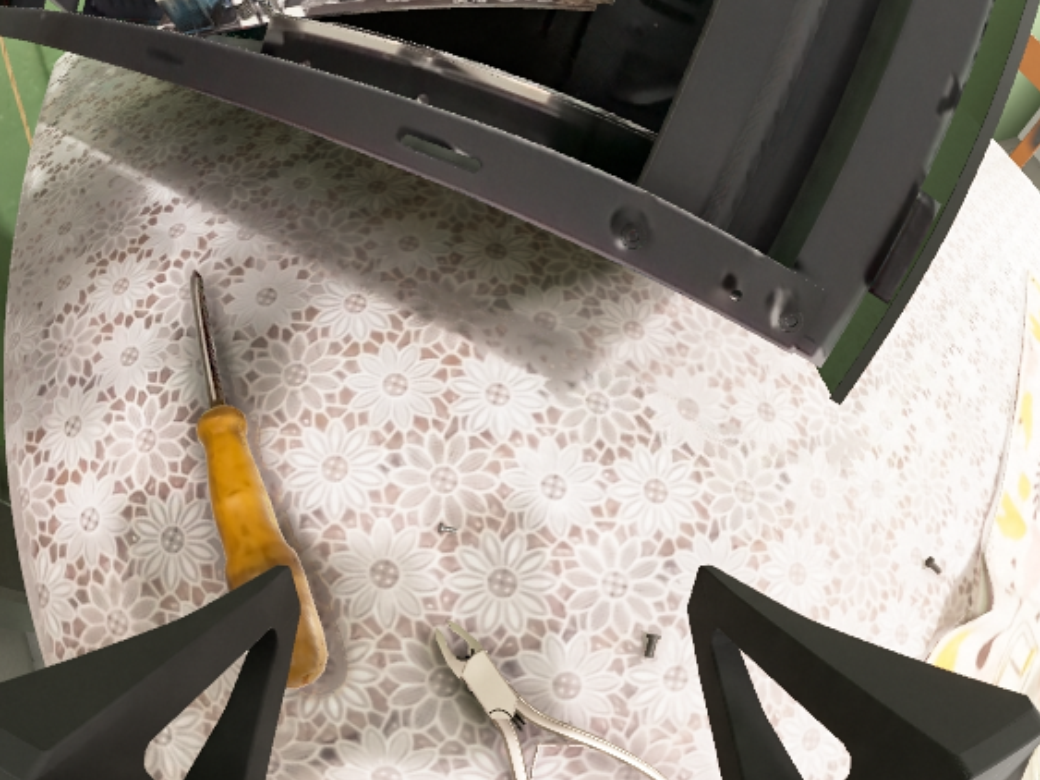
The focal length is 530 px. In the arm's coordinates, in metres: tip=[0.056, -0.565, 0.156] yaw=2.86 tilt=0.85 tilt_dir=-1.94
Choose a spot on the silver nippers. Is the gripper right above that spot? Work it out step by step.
Silver nippers: at (503, 708)
Spot straight below the gripper: (472, 608)
Error right in the picture ≈ 0.009 m
Error up in the picture ≈ -0.033 m
Picture right, in the arm's axes = (cos(yaw), sin(yaw)) = (cos(2.86), sin(2.86)) = (-0.961, 0.278)
Picture up, in the arm's axes = (-sin(yaw), cos(yaw)) = (-0.278, -0.961)
Move = error right × picture right + error up × picture up = 0.009 × (-0.961, 0.278) + (-0.033) × (-0.278, -0.961) = (0.001, 0.034) m
New position = tip + move = (0.056, -0.565) + (0.001, 0.034) = (0.057, -0.531) m
Distance to move = √(0.001² + 0.034²) = 0.034 m
Lined up (within 0.02 m)? 0.034 ≥ 0.02, so no
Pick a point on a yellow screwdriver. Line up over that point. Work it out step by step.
Yellow screwdriver: at (226, 455)
Spot straight below the gripper: (472, 608)
Error right in the picture ≈ -0.082 m
Error up in the picture ≈ 0.039 m
Picture right, in the arm's axes = (cos(yaw), sin(yaw)) = (cos(2.86), sin(2.86)) = (-0.961, 0.278)
Picture up, in the arm's axes = (-sin(yaw), cos(yaw)) = (-0.278, -0.961)
Move = error right × picture right + error up × picture up = -0.082 × (-0.961, 0.278) + 0.039 × (-0.278, -0.961) = (0.068, -0.060) m
New position = tip + move = (0.056, -0.565) + (0.068, -0.060) = (0.124, -0.625) m
Distance to move = √(0.068² + (-0.060)²) = 0.091 m
Lined up before moving (within 0.02 m)? 0.091 ≥ 0.02, so no
